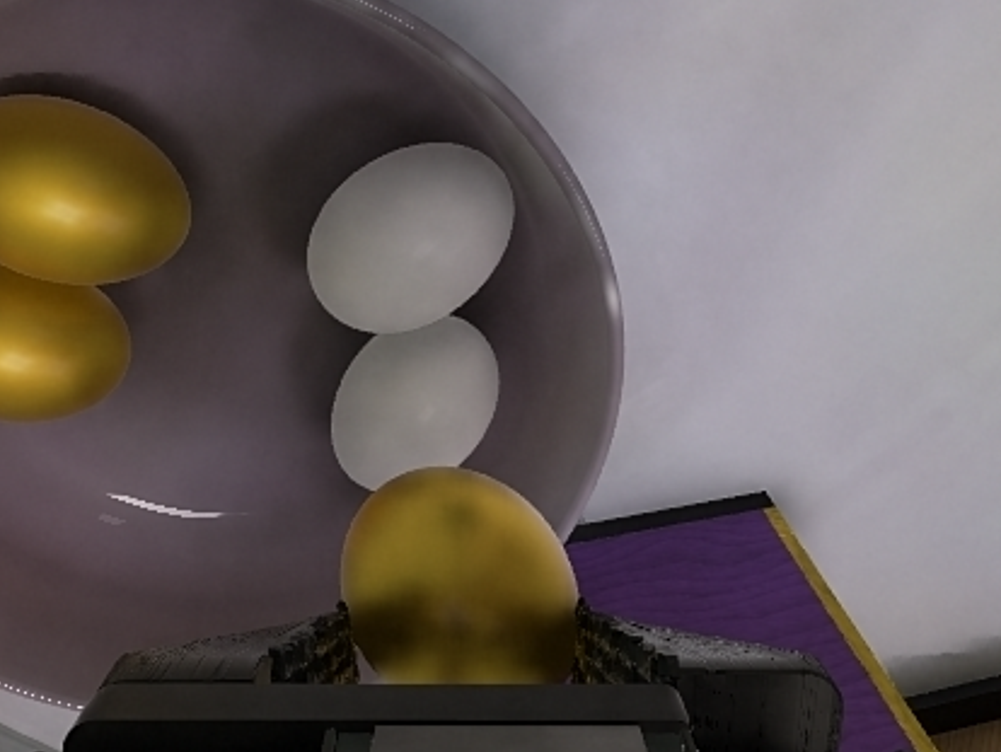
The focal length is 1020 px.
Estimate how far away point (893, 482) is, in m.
0.378
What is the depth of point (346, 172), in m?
0.281
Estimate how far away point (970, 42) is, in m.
0.289
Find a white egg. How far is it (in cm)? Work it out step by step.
Pixel: (426, 243)
Opposite edges: (332, 314), (489, 157)
Size in pixels = √((489 - 332)² + (314 - 157)²) = 222 px
Real size ≈ 5.7 cm
Distance = focal length · real size / size in pixels = 1020 · 5.7 / 222 = 26.2 cm
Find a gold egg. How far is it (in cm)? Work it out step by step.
Pixel: (105, 180)
Opposite edges: (18, 273), (99, 111)
Size in pixels = √((99 - 18)² + (273 - 111)²) = 181 px
Real size ≈ 4.3 cm
Distance = focal length · real size / size in pixels = 1020 · 4.3 / 181 = 24.2 cm
